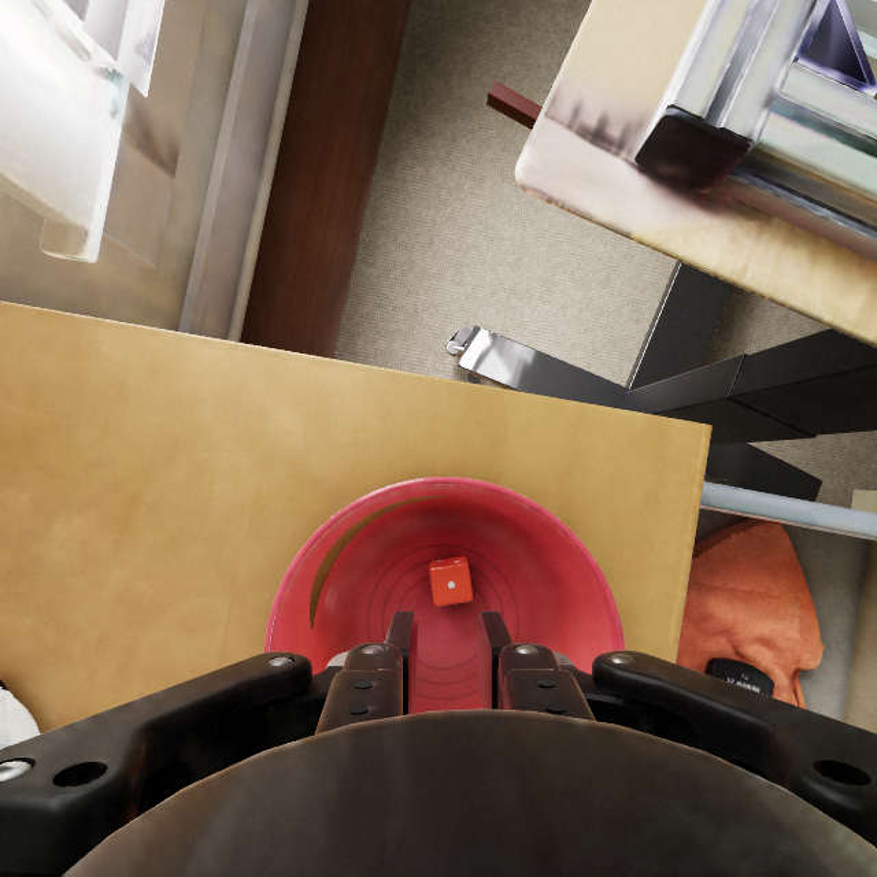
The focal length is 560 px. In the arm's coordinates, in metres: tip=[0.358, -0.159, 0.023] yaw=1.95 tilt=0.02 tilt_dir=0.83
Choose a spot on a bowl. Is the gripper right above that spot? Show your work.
Bowl: pixel (335, 551)
Spot straight below the gripper: (444, 602)
Offset right in the image ≈ -0.042 m
Offset up in the image ≈ 0.019 m
Image right, in the arm's axes = (cos(yaw), sin(yaw)) = (cos(1.95), sin(1.95)) = (-0.370, 0.929)
Image up, in the arm's axes = (-sin(yaw), cos(yaw)) = (-0.929, -0.370)
Move = offset right × image right + offset up × image up = -0.042 × (-0.370, 0.929) + 0.019 × (-0.929, -0.370) = (-0.002, -0.046) m
New position = tip + move = (0.358, -0.159) + (-0.002, -0.046) = (0.356, -0.205) m
Length of the move = √((-0.002)² + (-0.046)²) = 0.046 m
Lined up (within 0.02 m)? 0.046 ≥ 0.02, so no
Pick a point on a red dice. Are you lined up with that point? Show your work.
Red dice: pixel (447, 588)
Spot straight below the gripper: (444, 602)
Offset right in the image ≈ 0.001 m
Offset up in the image ≈ 0.005 m
Image right, in the arm's axes = (cos(yaw), sin(yaw)) = (cos(1.95), sin(1.95)) = (-0.370, 0.929)
Image up, in the arm's axes = (-sin(yaw), cos(yaw)) = (-0.929, -0.370)
Move = offset right × image right + offset up × image up = 0.001 × (-0.370, 0.929) + 0.005 × (-0.929, -0.370) = (-0.005, -0.001) m
New position = tip + move = (0.358, -0.159) + (-0.005, -0.001) = (0.353, -0.160) m
Length of the move = √((-0.005)² + (-0.001)²) = 0.005 m
Lined up (within 0.02 m)? 0.005 < 0.02, so yes
